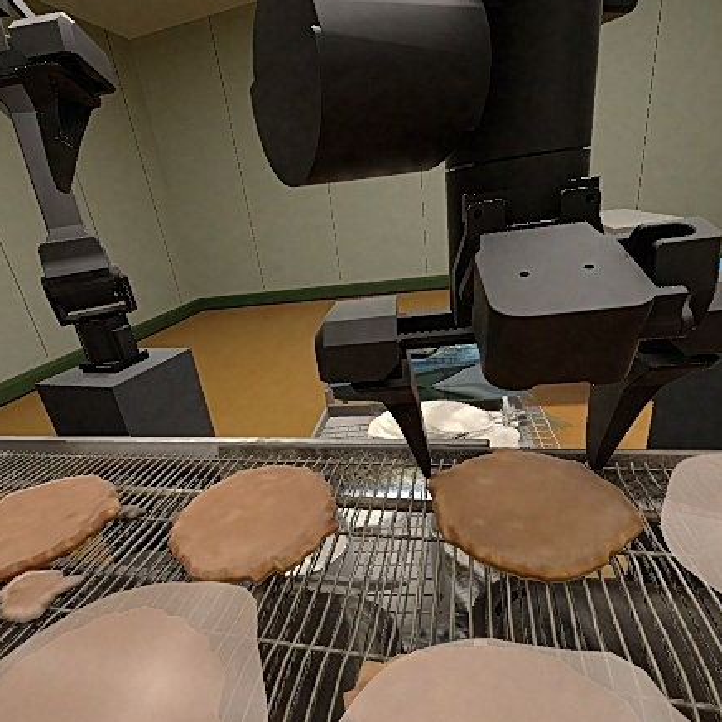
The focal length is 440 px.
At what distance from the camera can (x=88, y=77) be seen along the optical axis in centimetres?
34.4

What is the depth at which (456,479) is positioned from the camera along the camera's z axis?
24.1 cm

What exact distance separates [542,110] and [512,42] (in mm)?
24

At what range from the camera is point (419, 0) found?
136 millimetres

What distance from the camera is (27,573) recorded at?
0.690ft

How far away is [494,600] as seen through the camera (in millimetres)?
352

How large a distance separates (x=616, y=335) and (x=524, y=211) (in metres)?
0.066

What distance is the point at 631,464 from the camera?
251 mm

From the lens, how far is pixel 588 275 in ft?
0.483

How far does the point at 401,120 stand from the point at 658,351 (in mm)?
154

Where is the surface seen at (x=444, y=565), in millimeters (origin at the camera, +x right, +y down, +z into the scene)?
(92, 231, 480)

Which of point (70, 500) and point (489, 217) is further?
point (70, 500)

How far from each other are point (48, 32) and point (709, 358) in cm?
42.1

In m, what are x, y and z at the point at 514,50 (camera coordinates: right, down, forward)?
(0.052, -0.104, 0.164)

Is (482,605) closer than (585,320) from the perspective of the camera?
No

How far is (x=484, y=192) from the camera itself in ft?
0.584

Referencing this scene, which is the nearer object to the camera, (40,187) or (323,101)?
(323,101)
